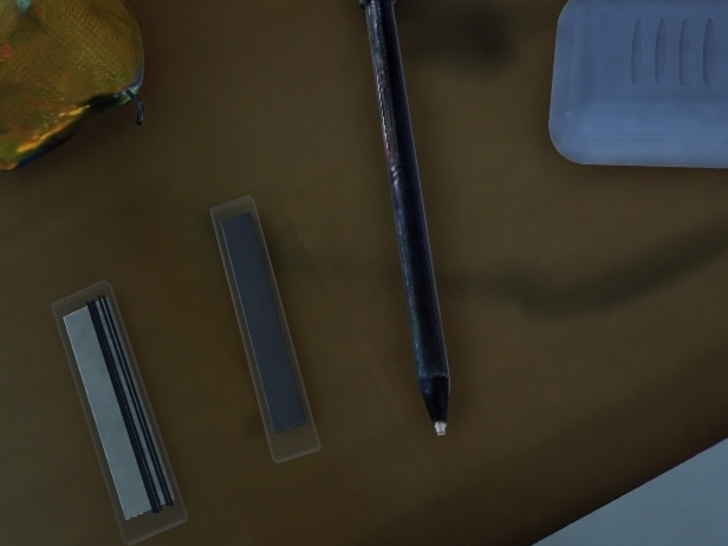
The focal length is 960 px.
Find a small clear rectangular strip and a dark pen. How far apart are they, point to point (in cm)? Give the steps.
Small clear rectangular strip: at (114, 376), depth: about 24.2 cm
Dark pen: at (394, 89), depth: about 24.2 cm
Gap in the image plane: about 10.1 cm
Depth gap = 24.2 - 24.2 = 0.0 cm
Total distance = sqrt(gap in the image plane^2 + depth gap^2) = sqrt(10.1^2 + 0.0^2) = 10.1 cm
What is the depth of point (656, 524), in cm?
19.4
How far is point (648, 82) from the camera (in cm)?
21.3
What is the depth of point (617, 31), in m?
0.217
